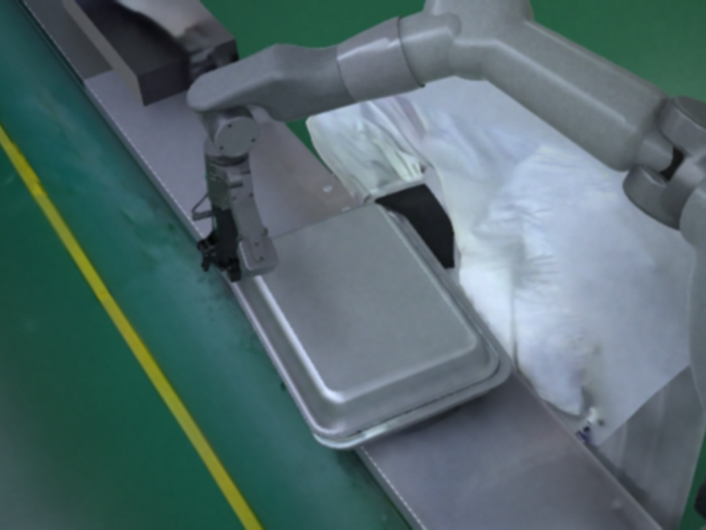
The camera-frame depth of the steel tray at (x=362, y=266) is 5.4 feet.
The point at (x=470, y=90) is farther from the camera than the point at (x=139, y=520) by 1.7 feet.
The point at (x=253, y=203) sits 4.9 feet from the camera.
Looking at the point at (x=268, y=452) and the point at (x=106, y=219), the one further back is the point at (x=106, y=219).
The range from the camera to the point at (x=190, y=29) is 7.0 feet.
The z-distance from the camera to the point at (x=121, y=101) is 6.9 feet.
